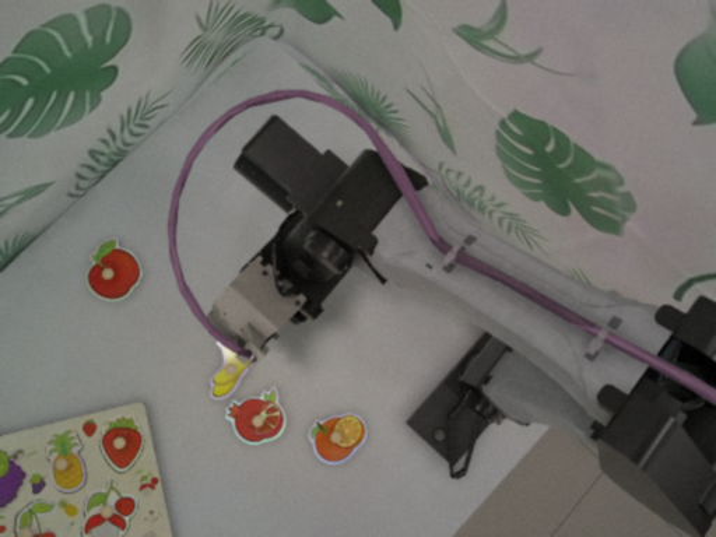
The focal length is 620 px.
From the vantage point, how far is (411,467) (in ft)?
2.40

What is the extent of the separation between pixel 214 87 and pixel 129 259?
23.1 cm

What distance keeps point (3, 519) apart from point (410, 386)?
18.66 inches

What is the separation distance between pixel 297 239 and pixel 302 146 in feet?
0.33

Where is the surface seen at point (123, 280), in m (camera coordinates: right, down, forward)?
(-0.271, 0.014, 0.714)

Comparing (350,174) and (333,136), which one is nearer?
(350,174)

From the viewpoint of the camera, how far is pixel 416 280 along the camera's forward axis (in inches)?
15.48

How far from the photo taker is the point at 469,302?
36.1cm

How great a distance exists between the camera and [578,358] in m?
0.32

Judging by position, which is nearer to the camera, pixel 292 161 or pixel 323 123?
pixel 292 161

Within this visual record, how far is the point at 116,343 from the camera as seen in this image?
710 mm

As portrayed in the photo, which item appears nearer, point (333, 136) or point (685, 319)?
point (685, 319)

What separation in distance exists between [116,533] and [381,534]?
29.7 centimetres

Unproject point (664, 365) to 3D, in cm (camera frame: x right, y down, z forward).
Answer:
(15.1, 4.8, 30.4)

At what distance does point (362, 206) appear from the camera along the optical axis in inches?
16.14

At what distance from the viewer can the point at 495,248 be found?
0.37 m

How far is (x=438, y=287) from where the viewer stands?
377 mm
